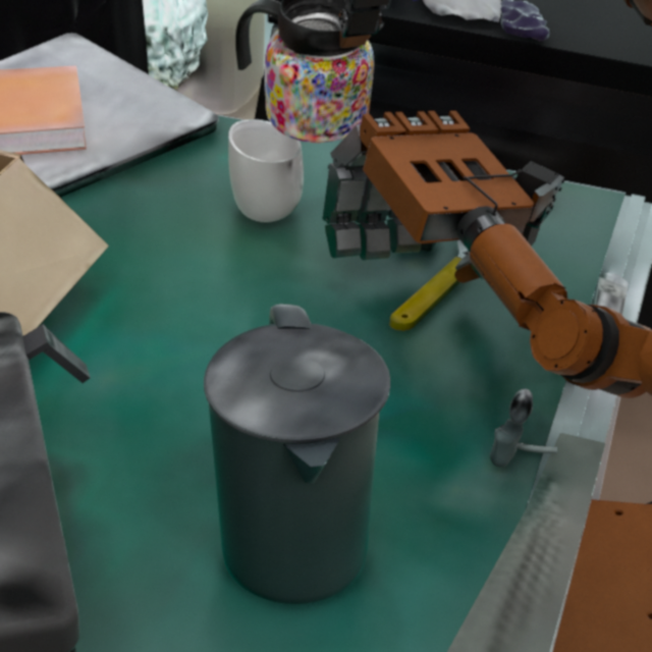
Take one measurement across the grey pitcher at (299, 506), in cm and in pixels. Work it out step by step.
Physical size ≈ 11.9 cm
Endpoints: (218, 502), (370, 510)
Size in pixels = √((370 − 218)² + (510 − 502)²) = 152 px
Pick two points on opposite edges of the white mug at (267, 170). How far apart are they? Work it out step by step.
Physical size ≈ 8.1 cm
Endpoints: (229, 170), (303, 170)
Size in pixels = 303 − 229 = 74 px
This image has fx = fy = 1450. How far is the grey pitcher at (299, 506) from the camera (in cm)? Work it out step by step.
Distance from the camera = focal length × physical size ÷ size in pixels = 1450 × 11.9 ÷ 152 = 113.5 cm
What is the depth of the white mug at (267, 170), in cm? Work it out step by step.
Distance from the camera = focal length × physical size ÷ size in pixels = 1450 × 8.1 ÷ 74 = 158.7 cm
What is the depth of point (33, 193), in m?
1.433
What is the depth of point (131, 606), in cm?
113.5
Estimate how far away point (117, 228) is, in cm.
158.1
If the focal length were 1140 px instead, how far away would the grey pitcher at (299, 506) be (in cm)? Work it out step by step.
Distance from the camera = focal length × physical size ÷ size in pixels = 1140 × 11.9 ÷ 152 = 89.2 cm
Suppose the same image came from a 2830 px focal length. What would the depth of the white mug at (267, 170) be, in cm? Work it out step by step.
Distance from the camera = focal length × physical size ÷ size in pixels = 2830 × 8.1 ÷ 74 = 309.8 cm
